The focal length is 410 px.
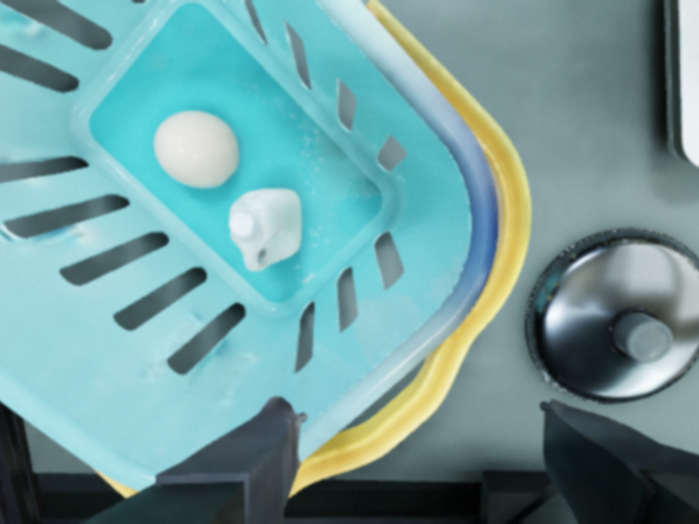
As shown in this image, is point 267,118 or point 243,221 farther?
point 267,118

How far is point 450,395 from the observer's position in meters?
0.277

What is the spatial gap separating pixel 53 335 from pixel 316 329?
110mm

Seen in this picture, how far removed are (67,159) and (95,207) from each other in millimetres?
32

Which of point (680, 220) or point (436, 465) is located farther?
point (436, 465)

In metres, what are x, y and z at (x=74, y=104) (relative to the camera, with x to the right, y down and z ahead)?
(-0.158, -0.092, 0.250)

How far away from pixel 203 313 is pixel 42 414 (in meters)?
0.090

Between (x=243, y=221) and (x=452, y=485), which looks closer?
(x=243, y=221)

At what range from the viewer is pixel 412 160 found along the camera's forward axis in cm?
17.0

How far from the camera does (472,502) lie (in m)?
0.297

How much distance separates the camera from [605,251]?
0.765ft

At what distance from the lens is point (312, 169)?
0.250 metres

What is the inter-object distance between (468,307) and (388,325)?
36 mm

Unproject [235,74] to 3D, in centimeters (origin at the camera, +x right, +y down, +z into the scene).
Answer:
(-6.5, -10.8, 24.2)

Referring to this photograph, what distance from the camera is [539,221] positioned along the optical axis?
0.246 m

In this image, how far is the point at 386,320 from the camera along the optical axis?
0.161m

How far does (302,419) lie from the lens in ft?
0.279
